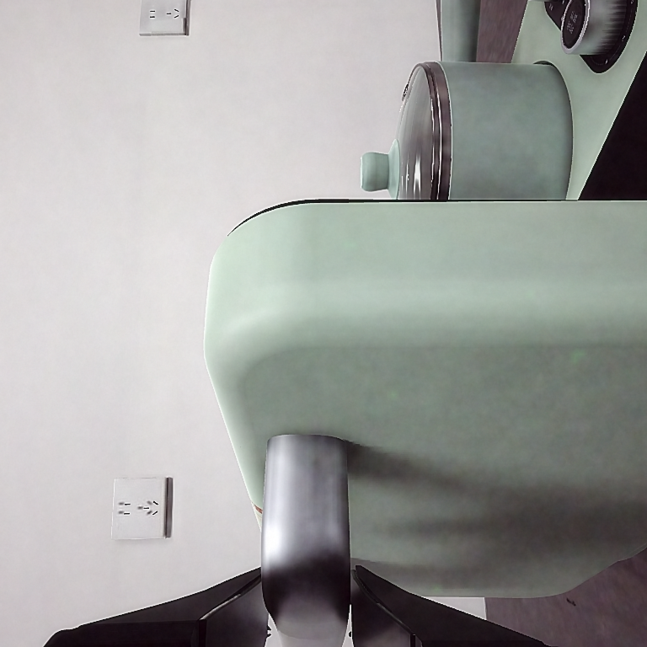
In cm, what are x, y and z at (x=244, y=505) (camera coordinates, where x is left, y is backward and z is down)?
(11.6, -74.3, 26.8)

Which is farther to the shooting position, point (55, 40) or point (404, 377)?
point (55, 40)

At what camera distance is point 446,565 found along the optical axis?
0.230 metres

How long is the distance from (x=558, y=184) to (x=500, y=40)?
14.74 inches

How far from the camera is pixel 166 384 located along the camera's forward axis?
0.783 metres

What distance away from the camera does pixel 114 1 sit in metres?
0.946

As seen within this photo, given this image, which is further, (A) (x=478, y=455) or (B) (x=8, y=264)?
(B) (x=8, y=264)

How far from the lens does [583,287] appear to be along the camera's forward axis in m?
0.099

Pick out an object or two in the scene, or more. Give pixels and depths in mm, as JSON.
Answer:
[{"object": "clear lid", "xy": [408, 177], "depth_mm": 366}]

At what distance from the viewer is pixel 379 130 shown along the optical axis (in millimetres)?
885

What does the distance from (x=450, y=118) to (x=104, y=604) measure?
0.765 metres

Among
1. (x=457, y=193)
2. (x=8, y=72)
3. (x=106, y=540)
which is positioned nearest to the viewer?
(x=457, y=193)

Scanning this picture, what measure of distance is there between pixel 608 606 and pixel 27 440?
0.770 meters

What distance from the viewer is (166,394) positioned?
30.69 inches

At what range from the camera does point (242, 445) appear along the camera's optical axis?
140mm

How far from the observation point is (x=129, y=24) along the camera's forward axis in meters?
0.935

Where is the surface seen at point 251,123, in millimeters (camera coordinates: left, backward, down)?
(127, -888, -353)

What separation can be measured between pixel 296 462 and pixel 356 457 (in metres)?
0.021
